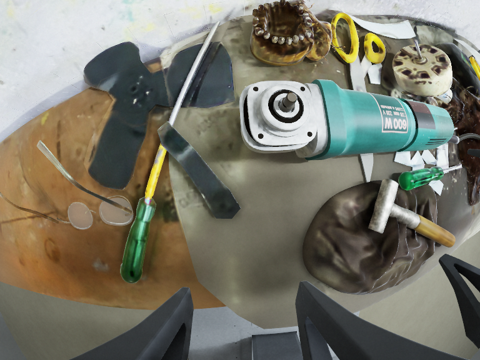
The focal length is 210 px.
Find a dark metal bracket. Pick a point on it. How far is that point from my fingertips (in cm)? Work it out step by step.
Where the fingertips would meet: pixel (244, 296), depth: about 7.6 cm
Dark metal bracket: pixel (174, 140), depth: about 21.5 cm
Ahead = object depth - fingertip depth = 21.5 - 7.6 = 13.9 cm
Right of the fingertips: about -7.3 cm
Down from the fingertips: about -9.1 cm
Distance = sqrt(ahead^2 + right^2 + down^2) = sqrt(13.9^2 + (-7.3)^2 + (-9.1)^2) = 18.1 cm
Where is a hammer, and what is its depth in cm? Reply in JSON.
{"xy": [382, 210], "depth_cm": 19.5}
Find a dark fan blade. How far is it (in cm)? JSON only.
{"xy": [107, 149], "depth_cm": 23.0}
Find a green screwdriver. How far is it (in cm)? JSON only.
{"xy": [137, 257], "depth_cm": 21.1}
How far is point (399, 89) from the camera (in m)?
0.238
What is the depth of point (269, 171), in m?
0.236
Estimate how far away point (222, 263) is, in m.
0.235
